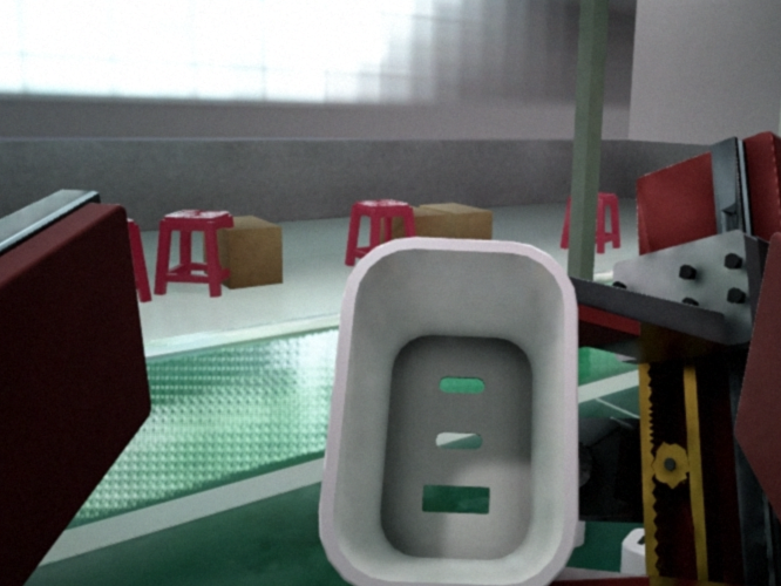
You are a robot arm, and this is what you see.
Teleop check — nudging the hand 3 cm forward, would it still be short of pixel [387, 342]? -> Yes
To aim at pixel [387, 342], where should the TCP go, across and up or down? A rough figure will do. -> Left: 1 cm, down: 3 cm
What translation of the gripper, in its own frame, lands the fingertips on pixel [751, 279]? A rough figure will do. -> Right: 6 cm, down: 3 cm, forward: 8 cm
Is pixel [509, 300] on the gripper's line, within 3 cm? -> Yes
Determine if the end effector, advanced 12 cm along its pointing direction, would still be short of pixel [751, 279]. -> No
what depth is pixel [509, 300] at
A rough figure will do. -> 12 cm
